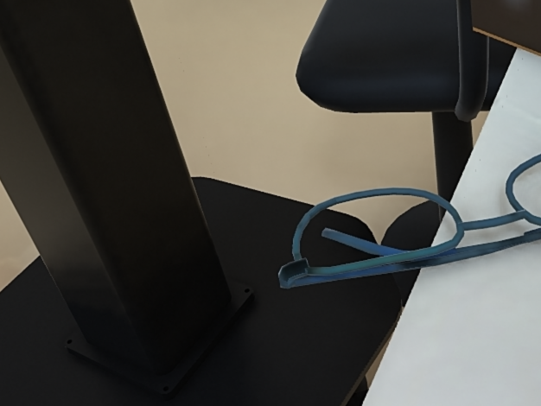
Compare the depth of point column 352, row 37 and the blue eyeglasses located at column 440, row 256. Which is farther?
point column 352, row 37
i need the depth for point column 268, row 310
937mm
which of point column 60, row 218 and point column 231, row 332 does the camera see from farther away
point column 231, row 332
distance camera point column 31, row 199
767mm
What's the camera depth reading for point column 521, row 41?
352mm
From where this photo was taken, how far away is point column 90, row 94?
686mm
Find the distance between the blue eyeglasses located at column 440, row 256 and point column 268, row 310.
684mm
